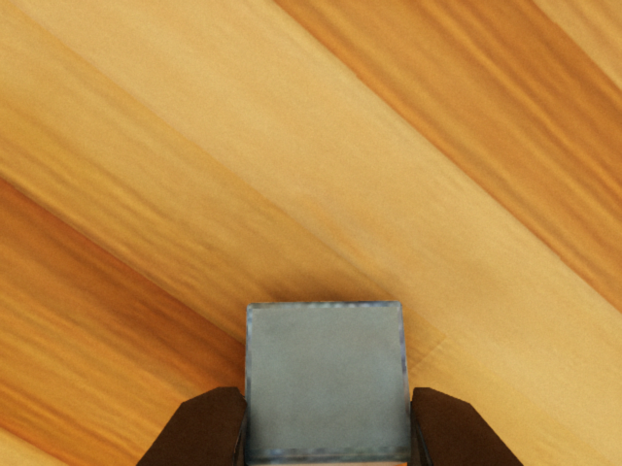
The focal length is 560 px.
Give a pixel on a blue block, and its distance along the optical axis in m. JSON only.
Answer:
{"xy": [320, 366], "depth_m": 0.100}

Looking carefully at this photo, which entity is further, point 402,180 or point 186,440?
point 402,180

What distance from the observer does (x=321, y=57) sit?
0.104 m

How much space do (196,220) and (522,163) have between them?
0.067 meters

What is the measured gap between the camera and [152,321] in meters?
0.126

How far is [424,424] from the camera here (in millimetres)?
91

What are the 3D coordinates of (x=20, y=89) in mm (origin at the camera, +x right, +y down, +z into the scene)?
(-55, -27, 106)

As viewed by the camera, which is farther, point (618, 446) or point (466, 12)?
point (618, 446)

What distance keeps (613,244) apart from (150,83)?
10.0cm

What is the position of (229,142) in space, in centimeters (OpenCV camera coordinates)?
(-1.6, -1.8, 11.0)

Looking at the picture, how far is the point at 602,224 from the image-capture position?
0.116 meters

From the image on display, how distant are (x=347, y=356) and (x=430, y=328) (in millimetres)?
32

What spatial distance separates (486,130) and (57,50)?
8.2 cm

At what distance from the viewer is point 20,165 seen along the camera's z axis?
4.40 inches

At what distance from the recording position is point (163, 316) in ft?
0.411

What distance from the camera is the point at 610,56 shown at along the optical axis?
10.3cm

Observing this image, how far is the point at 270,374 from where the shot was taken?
10.0 centimetres

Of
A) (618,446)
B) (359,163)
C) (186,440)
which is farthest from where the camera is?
(618,446)
